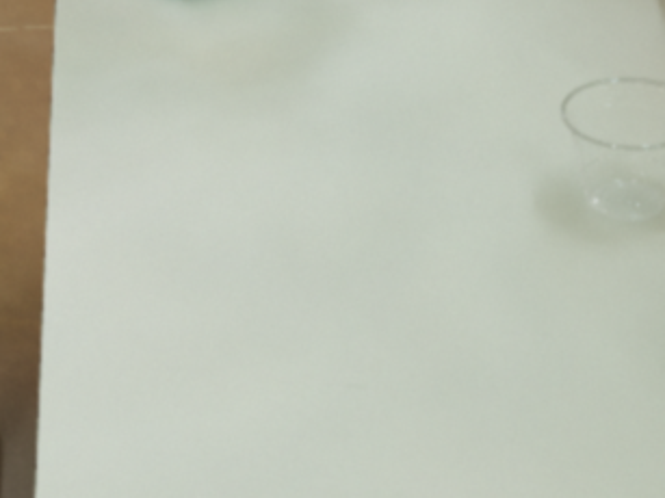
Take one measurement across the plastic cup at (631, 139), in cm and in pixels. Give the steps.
Real size ≈ 10.4 cm
Opposite edges: (631, 77), (631, 220)
Apparent size = 220 − 77 = 143 px
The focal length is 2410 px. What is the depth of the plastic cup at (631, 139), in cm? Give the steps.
Depth = focal length × real size / apparent size = 2410 × 10.4 / 143 = 175.3 cm
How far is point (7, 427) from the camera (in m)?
2.773
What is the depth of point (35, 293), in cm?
300.8
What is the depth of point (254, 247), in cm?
170.3
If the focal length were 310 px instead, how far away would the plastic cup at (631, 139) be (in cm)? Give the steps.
Depth = focal length × real size / apparent size = 310 × 10.4 / 143 = 22.5 cm
